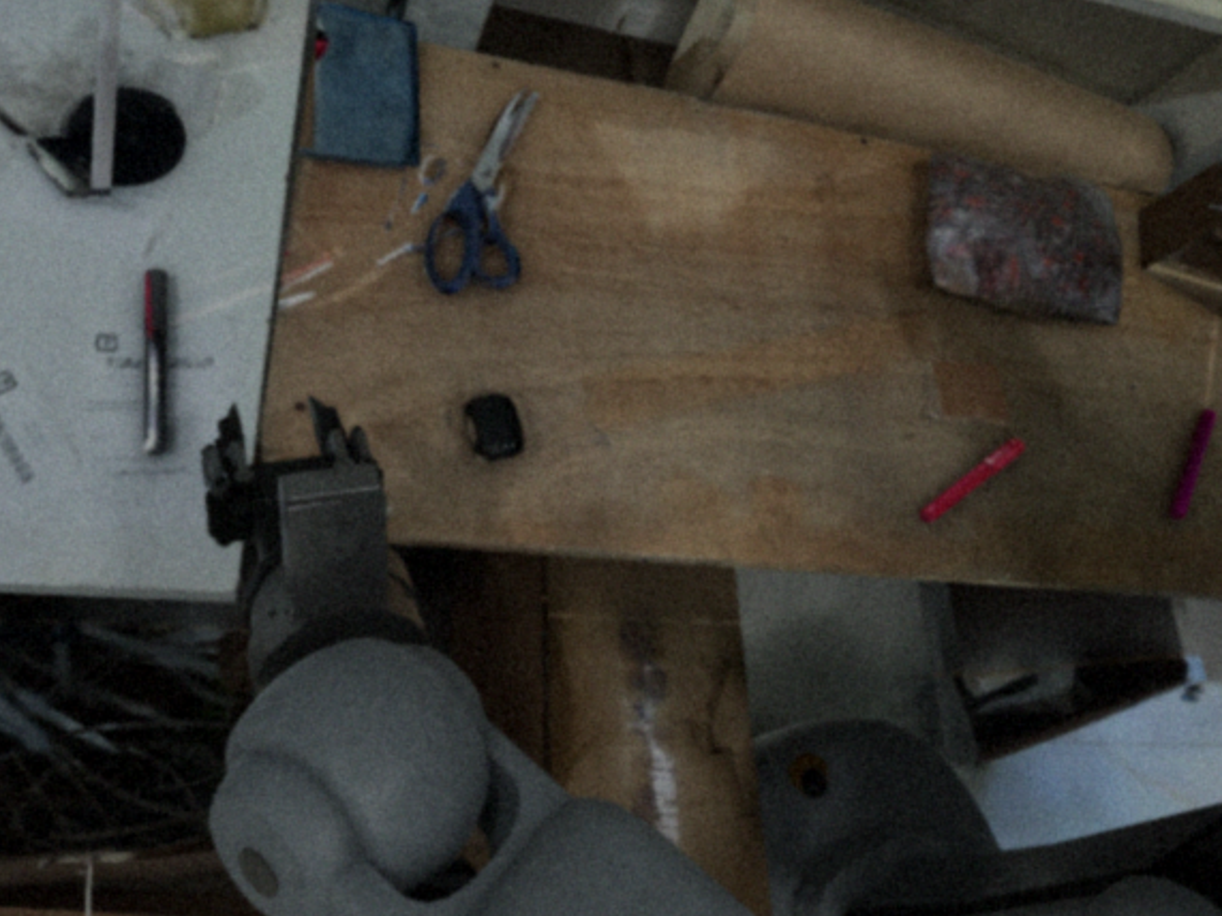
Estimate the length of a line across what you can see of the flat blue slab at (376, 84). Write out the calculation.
Real size ≈ 9.0 cm
Edges: (314, 82), (418, 86)
Size in pixels = √((418 − 314)² + (86 − 82)²) = 104 px
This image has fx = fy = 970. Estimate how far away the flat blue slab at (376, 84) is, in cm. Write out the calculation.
Distance = focal length × real size / size in pixels = 970 × 9.0 / 104 = 83.9 cm
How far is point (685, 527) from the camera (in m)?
0.757
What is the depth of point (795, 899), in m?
1.304
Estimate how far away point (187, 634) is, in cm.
121.6
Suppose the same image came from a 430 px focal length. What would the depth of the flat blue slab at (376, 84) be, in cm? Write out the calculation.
Distance = focal length × real size / size in pixels = 430 × 9.0 / 104 = 37.2 cm
